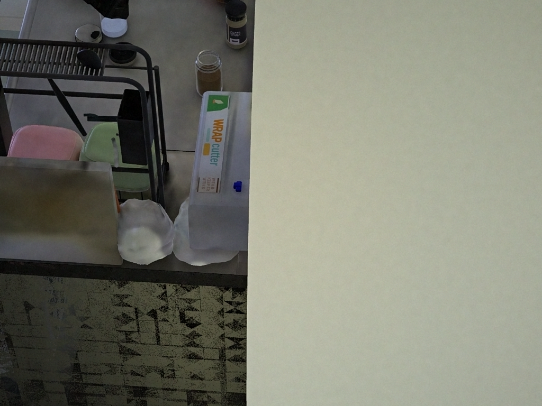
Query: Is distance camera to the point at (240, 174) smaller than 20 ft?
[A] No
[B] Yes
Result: [B]
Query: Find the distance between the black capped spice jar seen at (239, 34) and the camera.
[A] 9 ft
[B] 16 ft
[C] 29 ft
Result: [A]
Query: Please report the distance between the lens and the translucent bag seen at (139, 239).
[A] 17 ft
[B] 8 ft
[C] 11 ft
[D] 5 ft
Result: [B]
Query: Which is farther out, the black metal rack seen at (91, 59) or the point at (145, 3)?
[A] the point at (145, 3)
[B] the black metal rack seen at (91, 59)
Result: [A]
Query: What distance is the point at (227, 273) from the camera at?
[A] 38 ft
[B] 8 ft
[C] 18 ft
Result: [B]
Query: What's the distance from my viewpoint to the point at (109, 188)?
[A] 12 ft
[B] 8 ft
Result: [B]
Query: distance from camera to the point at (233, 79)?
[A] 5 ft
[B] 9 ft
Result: [B]
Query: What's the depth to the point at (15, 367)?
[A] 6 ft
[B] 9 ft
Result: [B]
